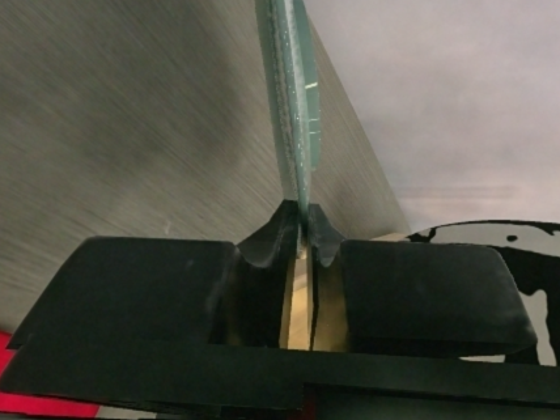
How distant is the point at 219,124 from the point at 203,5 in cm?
11.9

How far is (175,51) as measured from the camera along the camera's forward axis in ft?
0.890

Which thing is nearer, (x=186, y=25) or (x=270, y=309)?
(x=270, y=309)

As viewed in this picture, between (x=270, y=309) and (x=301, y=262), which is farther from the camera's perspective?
(x=301, y=262)

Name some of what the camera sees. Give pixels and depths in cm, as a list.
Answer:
- grey green plate (289,72): 9.0 cm

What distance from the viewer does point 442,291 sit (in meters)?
0.036

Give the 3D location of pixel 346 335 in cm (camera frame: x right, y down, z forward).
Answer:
(0.8, 1.4, 3.7)

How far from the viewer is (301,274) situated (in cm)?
36.1

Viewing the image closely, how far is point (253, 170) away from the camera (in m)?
0.360

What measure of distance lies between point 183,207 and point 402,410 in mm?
284

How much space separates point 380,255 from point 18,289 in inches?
9.87

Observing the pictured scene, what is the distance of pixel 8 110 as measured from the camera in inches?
7.73

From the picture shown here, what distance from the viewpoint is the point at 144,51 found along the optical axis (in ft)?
0.823

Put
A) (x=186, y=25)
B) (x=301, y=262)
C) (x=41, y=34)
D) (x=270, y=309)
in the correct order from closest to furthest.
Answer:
(x=270, y=309), (x=41, y=34), (x=186, y=25), (x=301, y=262)

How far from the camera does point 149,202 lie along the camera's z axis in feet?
0.886

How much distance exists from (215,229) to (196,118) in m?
0.114

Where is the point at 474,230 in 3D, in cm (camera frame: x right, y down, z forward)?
(23.9, 2.3, 35.1)

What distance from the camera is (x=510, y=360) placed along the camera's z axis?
1.003 feet
